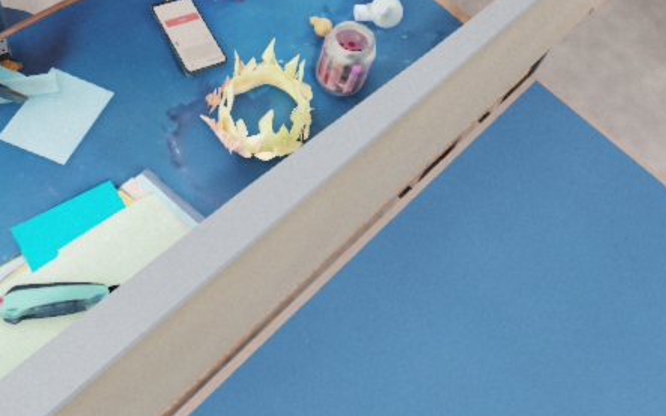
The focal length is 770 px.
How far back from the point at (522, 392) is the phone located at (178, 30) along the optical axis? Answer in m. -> 0.176 metres
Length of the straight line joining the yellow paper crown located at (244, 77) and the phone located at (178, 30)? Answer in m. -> 0.164 metres
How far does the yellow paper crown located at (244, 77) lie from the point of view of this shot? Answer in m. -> 1.277 metres
